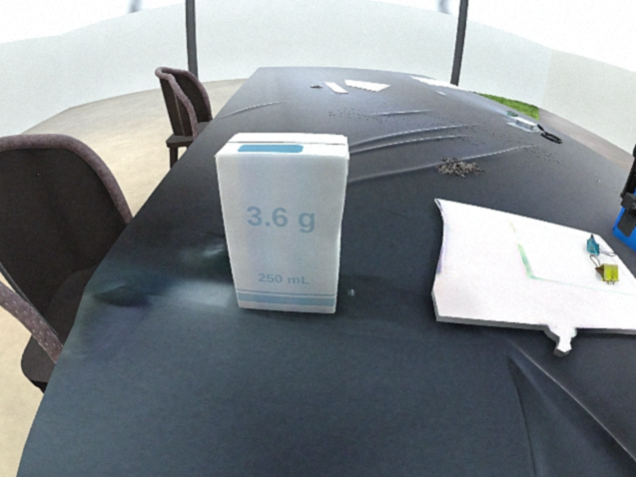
I need the actual distance from the white printed carton located at (300, 235) to the white board located at (541, 278), not the on-screen one. Tell me briefly. 0.209 meters or so.
I need the actual distance from the spot at (473, 246) to the spot at (239, 238), not the on-screen one. Tell me briefly. 0.198 meters or so.
I need the actual distance from the spot at (574, 270) to the spot at (406, 462), not the on-screen one. Tell me briefly. 0.244 meters or so.
I need the actual distance from the spot at (627, 221) to the spot at (423, 206), not the on-screen one. Tell me briefly. 0.213 meters or so.
Estimate depth: the white board located at (541, 278). Answer in a sentence. The depth is 0.226 meters.
What depth would a depth sensor at the camera report for the white printed carton located at (300, 235)? Answer in a sentence. The camera is 0.169 meters from the white printed carton located at (300, 235).
How far into the scene is the spot at (289, 221), counting from the camera? Tell me briefly. Depth: 0.164 meters.
